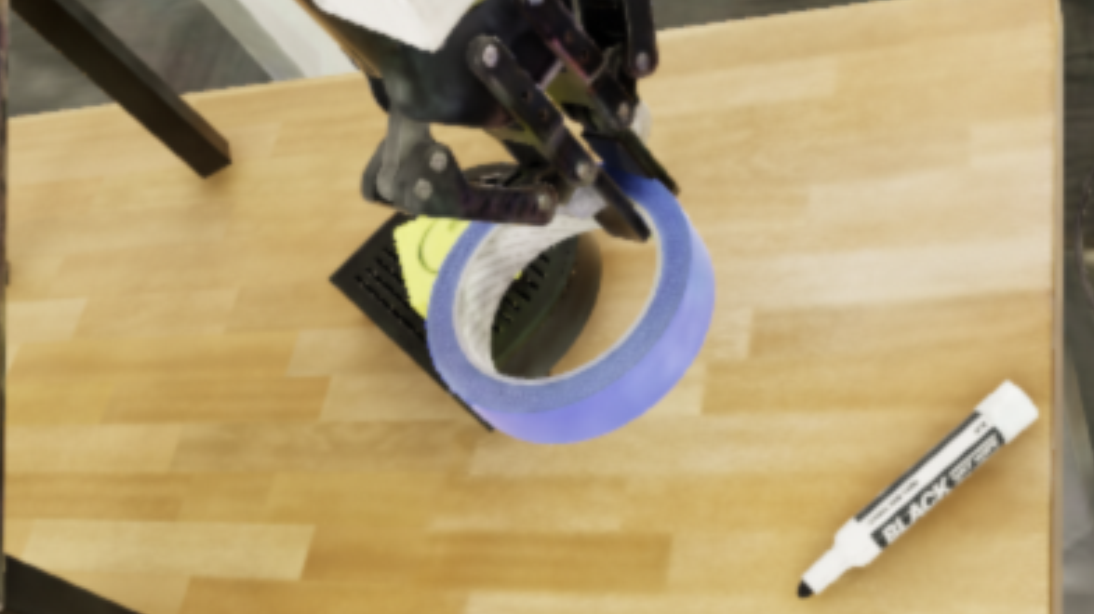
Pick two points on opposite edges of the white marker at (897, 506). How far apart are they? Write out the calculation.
True span ≈ 11.6 cm
Opposite edges: (798, 594), (1024, 396)
Span in pixels = √((1024 - 798)² + (594 - 396)²) = 300 px
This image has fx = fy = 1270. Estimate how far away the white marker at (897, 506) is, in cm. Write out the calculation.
Distance from the camera = focal length · true span / span in pixels = 1270 · 11.6 / 300 = 49.1 cm
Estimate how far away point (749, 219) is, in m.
0.602
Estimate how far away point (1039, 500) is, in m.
0.486
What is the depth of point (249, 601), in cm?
59.0
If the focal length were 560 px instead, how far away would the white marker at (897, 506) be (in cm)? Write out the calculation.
Distance from the camera = focal length · true span / span in pixels = 560 · 11.6 / 300 = 21.7 cm
